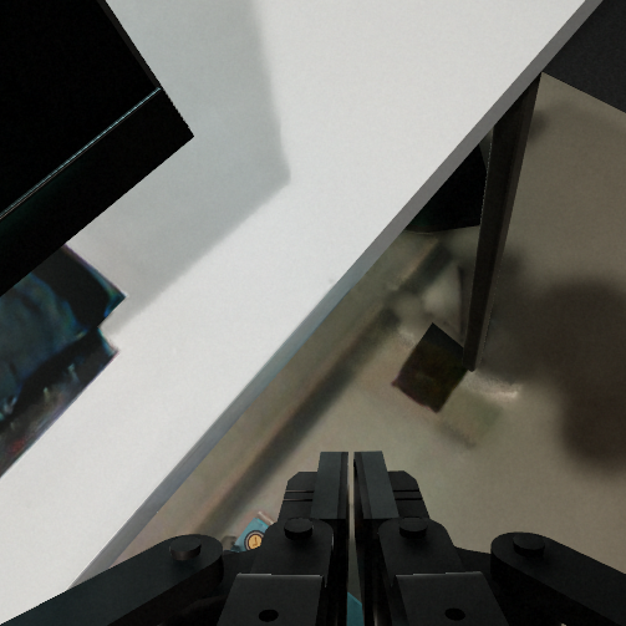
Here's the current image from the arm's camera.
Less than 0.58 meters from the camera: is that where the spot at pixel column 269, row 499 is?
no
Less than 0.61 meters from the camera: is that where the spot at pixel column 558, row 92 is?
no
Less than 0.21 meters from the camera: is that where the spot at pixel column 398, row 622 is?
yes
Less than 0.3 meters from the camera: is that where the spot at pixel column 102, row 289 is?
no
